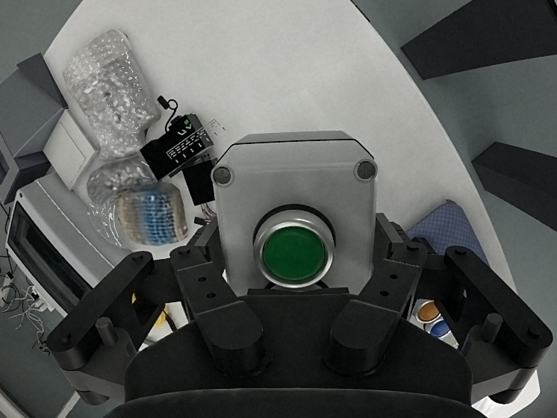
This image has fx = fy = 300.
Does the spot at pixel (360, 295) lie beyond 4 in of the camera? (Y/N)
N
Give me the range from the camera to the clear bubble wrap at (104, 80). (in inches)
approx. 11.2 in
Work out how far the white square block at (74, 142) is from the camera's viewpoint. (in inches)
approx. 12.8 in
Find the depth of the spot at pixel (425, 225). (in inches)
approx. 11.7 in
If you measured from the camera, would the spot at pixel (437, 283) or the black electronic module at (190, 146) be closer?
the spot at pixel (437, 283)
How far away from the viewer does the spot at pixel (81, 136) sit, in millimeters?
approx. 322 mm
